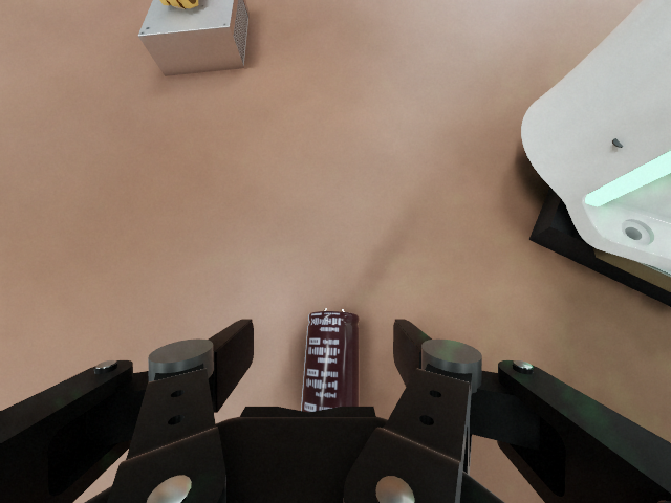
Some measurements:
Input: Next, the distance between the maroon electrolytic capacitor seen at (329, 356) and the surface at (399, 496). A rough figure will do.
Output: I'd say 4 inches.
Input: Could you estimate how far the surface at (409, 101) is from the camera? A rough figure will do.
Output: Close to 10 inches.
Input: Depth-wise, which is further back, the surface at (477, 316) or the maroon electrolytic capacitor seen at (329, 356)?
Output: The surface at (477, 316) is deeper.
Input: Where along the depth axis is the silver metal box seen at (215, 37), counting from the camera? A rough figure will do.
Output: Close to 10 inches.
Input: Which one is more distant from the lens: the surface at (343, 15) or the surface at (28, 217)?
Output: Farther: the surface at (343, 15)
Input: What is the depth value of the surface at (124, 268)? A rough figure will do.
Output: Its depth is about 7 inches.
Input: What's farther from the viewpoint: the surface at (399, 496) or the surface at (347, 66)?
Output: The surface at (347, 66), it's more distant.
